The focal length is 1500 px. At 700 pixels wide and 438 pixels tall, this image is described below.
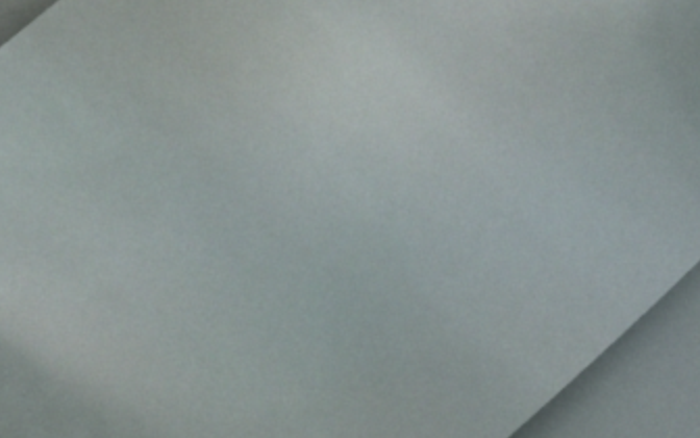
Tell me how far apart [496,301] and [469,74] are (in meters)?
0.032

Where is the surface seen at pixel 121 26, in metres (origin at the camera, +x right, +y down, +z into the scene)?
(-0.031, -0.026, 0.205)

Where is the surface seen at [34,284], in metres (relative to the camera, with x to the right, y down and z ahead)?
(-0.041, 0.008, 0.200)

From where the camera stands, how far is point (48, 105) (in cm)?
20.3

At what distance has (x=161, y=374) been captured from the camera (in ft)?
0.663

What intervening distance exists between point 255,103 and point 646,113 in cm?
5.5

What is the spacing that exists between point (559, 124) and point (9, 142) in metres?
0.075

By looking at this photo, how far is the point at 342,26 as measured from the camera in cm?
20.7

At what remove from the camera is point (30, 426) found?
0.656ft

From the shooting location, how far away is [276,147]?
0.206 m

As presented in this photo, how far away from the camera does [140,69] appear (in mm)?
205

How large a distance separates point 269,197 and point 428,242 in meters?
0.023

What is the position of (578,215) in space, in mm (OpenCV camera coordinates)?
(32, 0, 209)

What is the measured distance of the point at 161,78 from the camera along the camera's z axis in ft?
0.672

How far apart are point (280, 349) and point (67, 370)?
0.028m

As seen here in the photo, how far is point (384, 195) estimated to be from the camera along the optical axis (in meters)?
0.207

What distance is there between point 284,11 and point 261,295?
3.9cm

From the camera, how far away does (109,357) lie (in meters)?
0.201
